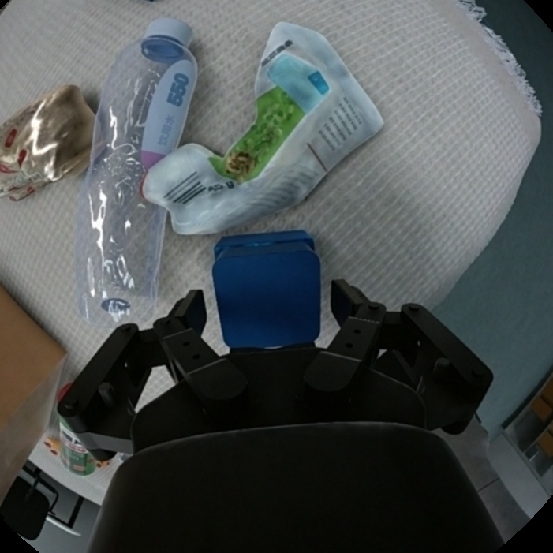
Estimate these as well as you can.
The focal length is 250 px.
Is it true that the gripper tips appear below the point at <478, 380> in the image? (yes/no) no
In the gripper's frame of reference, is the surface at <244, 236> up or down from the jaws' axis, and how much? up 3.0 centimeters
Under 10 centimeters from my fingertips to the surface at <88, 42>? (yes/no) no
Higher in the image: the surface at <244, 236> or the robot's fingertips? the surface at <244, 236>
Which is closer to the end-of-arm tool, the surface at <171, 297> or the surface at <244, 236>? the surface at <244, 236>
